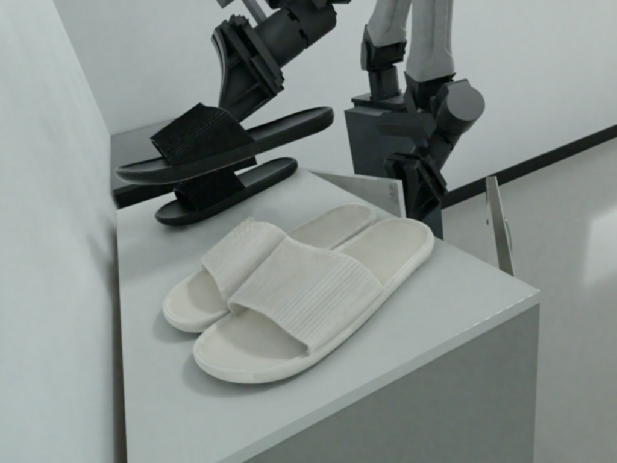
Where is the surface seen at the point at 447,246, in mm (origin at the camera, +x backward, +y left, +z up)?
(-417, -137, -15)

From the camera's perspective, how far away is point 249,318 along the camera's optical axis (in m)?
0.36

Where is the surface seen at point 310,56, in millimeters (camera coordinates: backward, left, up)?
(-1858, -9, 768)

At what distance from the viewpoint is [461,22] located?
83.04 inches

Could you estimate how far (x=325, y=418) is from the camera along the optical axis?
281mm

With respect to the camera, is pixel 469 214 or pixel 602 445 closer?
pixel 602 445

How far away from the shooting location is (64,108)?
2.372 feet

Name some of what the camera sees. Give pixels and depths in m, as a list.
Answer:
- white slipper (364, 269): 0.328 m
- black slipper (200, 152): 0.436 m

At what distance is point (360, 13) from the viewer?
1.89 metres

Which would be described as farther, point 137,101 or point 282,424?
point 137,101

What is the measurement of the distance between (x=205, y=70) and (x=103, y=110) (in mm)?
421

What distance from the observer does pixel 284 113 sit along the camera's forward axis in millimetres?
1892

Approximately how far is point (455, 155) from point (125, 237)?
2115 millimetres

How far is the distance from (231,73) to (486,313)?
39.1 centimetres

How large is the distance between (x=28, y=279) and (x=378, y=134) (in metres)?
0.72

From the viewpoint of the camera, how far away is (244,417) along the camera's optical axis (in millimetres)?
280

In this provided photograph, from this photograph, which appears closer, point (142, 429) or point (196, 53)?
point (142, 429)

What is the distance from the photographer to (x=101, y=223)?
24.93 inches
